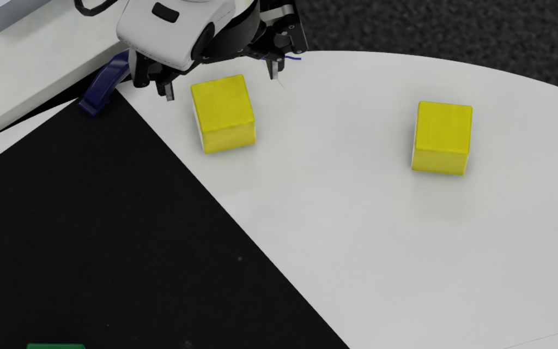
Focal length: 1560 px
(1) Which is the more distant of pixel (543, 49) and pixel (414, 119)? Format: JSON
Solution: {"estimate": "pixel (543, 49)"}
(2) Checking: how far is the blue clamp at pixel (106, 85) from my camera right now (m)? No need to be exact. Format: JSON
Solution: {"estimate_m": 1.5}
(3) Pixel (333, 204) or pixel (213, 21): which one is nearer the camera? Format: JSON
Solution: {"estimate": "pixel (213, 21)"}
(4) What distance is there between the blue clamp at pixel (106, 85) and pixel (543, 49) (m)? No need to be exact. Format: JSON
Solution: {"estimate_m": 1.1}
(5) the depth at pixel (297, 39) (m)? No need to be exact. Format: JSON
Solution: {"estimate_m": 1.3}
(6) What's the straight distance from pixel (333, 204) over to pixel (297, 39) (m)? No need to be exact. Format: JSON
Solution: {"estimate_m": 0.2}
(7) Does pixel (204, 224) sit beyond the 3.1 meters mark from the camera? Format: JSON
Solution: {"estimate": false}
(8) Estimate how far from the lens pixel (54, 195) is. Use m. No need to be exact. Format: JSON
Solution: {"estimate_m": 1.4}
